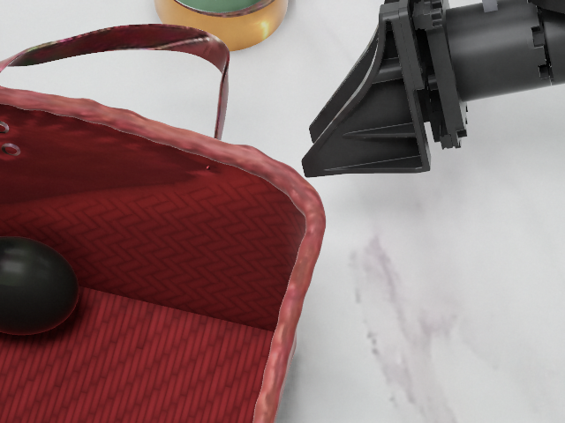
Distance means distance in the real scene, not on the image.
The spot at pixel (147, 380) and the spot at pixel (174, 404) sit about 2.3 centimeters from each other.
The distance from the camera to the spot at pixel (257, 168) is 102.7 centimeters.
The z-distance from the camera to the spot at pixel (73, 281) is 111.1 centimeters.
The camera depth at the spot at pixel (410, 260) is 119.9 centimeters.
Seen from the camera, the spot at pixel (147, 380) lies at a depth of 113.9 centimeters.
From the look of it, the spot at pixel (385, 91) is 109.5 centimeters from the camera.
The camera is separated from the spot at pixel (538, 173) by 124.0 centimeters.
The image puts the spot at pixel (174, 404) at a depth of 113.1 centimeters.
